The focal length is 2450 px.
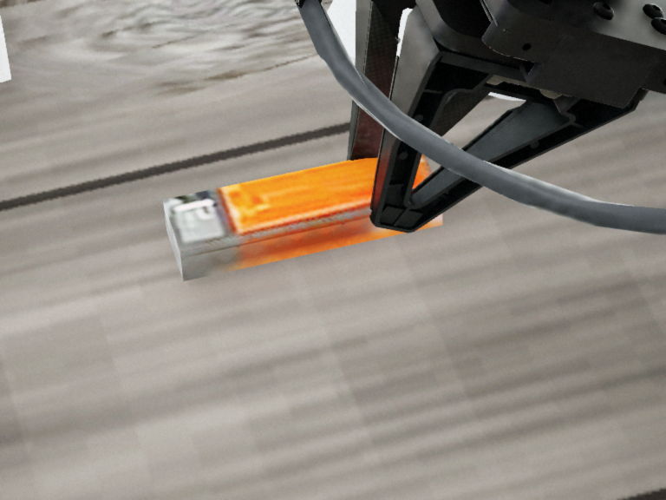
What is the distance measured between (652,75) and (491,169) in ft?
0.34

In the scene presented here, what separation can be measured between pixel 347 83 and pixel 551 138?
121 millimetres

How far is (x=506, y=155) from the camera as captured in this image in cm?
68.9

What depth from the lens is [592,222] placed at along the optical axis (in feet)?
1.74

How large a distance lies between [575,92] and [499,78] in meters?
0.02

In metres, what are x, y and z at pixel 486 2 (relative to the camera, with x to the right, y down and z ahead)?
(0.039, -0.062, 0.614)

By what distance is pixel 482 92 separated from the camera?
2.312 ft

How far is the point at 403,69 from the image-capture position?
65.3 cm

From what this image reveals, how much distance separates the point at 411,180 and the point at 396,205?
0.01 metres

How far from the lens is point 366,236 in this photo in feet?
2.31

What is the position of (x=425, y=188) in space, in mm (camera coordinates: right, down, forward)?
(26, -17, 695)

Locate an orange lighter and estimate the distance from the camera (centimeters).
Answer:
[265,218], 69.5 centimeters

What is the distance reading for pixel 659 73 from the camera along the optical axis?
633 mm

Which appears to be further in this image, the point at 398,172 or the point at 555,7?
the point at 398,172

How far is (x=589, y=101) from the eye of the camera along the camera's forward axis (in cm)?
66.9

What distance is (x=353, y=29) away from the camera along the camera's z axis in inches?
30.44

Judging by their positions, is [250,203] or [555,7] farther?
[250,203]

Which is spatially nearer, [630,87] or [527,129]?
[630,87]
